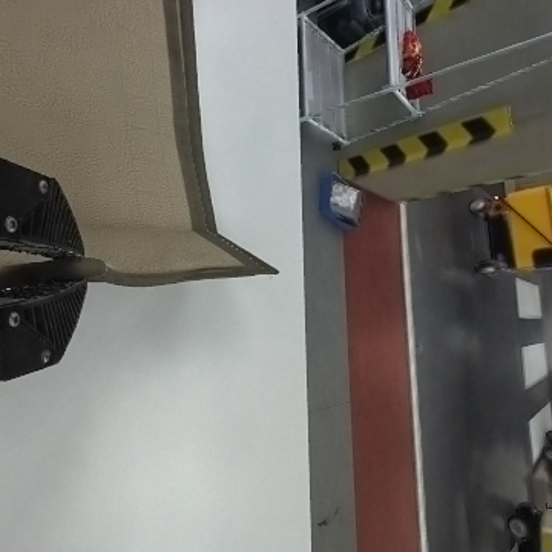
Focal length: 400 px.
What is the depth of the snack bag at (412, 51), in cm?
177.3
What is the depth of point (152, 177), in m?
0.347
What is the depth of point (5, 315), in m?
0.125
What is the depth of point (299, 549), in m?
0.454
